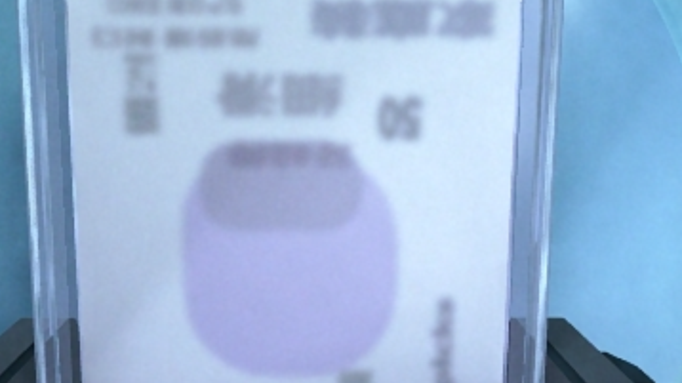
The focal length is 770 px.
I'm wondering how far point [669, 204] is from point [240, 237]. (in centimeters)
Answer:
9.3 cm
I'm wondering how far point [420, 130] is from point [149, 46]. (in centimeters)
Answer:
3.0 cm
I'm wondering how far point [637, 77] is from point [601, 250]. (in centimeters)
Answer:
3.2 cm
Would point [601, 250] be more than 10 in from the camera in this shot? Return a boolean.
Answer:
false
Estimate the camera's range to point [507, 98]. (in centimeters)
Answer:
8.4 cm
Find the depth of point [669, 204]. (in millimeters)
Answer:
144 mm
